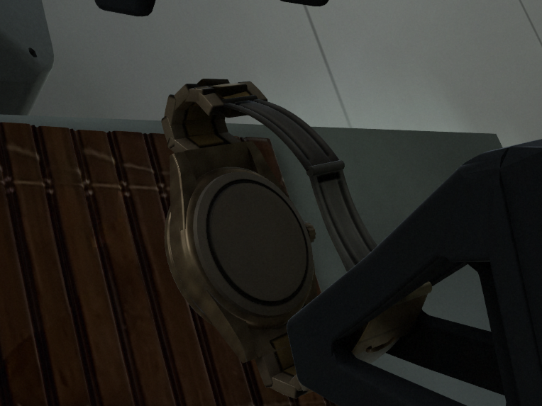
### How far into the scene is point (378,315), counting from the camera, in mm?
roughly 229 mm

### What depth does the camera see point (455,137) at, in mm?
roughly 436 mm

### Can you tell how far point (37,143) is from the camera, in mm?
roughly 337 mm

### Tell me the distance between point (455,137) and point (37,143). In mm, please.
roughly 174 mm

### Tell me the distance from the viewpoint to point (37,402). In mm, please.
roughly 289 mm

### Could you estimate how far point (84,287) is from the camera, in mm?
roughly 315 mm

### Estimate depth: point (47,168). In mm, please.
roughly 333 mm

### How far back from the lens is point (469,370), in mm?
roughly 238 mm

